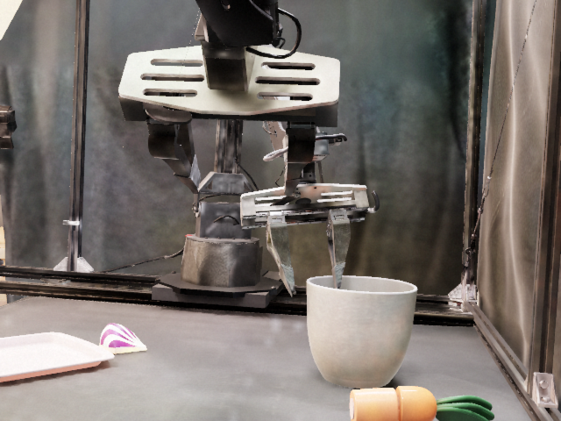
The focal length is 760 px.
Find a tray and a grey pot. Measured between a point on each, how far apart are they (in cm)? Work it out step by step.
Tray: pixel (28, 358), depth ≈ 87.6 cm
Grey pot: pixel (339, 331), depth ≈ 80.9 cm
Difference in the image plane ≈ 35.6 cm
Depth difference = 87.6 − 80.9 = 6.7 cm
Straight-line distance = √(difference in the image plane² + depth difference²) = √(35.6² + 6.7²) = 36.2 cm
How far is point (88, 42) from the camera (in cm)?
147.6
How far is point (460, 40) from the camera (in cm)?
136.6
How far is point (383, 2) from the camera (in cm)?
137.0
